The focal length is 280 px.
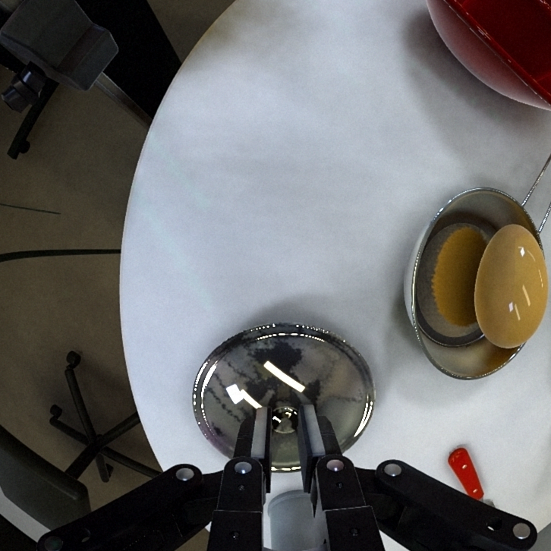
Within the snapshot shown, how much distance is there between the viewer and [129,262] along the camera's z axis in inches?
5.48

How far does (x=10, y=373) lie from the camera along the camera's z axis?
92.0cm

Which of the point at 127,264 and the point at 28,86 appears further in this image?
the point at 127,264

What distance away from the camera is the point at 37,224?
0.843m

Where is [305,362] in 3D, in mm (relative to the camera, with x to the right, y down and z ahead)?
(13, 38, 119)

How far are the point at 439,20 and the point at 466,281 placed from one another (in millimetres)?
162

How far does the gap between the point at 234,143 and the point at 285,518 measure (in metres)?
0.224

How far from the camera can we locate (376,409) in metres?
0.147

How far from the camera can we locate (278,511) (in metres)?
0.140

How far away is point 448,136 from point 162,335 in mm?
202

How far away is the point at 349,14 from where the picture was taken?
0.122 meters

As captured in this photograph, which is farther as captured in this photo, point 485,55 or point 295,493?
point 295,493

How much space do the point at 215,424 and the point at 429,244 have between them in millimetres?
146

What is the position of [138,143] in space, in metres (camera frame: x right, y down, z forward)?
(-0.472, -0.459, 0.815)

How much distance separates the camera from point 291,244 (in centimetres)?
13.8

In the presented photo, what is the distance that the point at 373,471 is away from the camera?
74mm

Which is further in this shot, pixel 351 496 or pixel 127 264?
pixel 127 264
